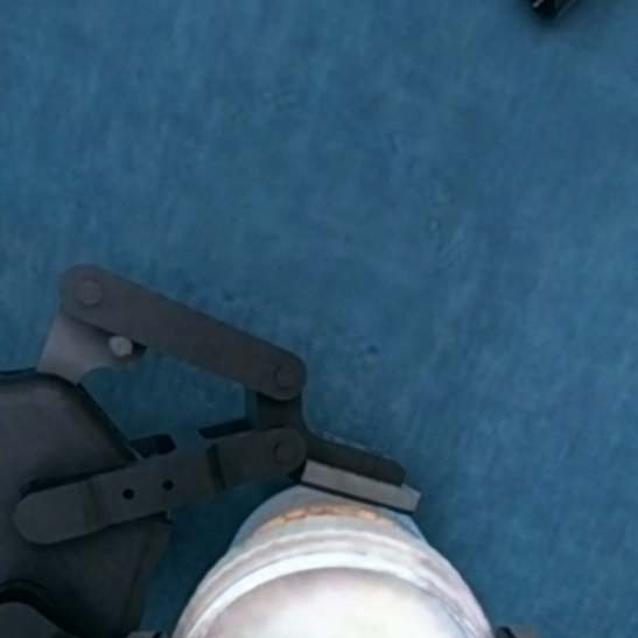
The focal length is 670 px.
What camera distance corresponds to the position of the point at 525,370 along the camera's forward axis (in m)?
0.225

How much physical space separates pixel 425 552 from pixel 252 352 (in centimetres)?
6.4

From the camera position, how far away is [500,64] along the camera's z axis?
234mm

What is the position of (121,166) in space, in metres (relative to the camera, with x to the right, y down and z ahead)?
(-0.061, -0.044, 0.231)

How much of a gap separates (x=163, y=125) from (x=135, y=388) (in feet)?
0.269

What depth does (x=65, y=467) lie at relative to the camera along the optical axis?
152mm

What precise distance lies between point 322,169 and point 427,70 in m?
0.044

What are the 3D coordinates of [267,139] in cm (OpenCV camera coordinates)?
(-1.6, -5.2, 23.2)

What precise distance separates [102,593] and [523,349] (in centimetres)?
15.1

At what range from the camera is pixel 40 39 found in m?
0.235

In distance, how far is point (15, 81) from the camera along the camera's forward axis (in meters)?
0.234

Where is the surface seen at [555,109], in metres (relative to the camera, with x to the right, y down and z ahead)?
(0.076, -0.062, 0.233)

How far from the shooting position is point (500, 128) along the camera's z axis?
23.2 centimetres

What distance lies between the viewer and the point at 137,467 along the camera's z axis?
0.497 feet

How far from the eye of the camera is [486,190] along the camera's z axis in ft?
0.756

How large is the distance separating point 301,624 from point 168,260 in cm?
13.7

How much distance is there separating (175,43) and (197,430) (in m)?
0.124

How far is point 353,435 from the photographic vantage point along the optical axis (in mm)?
223
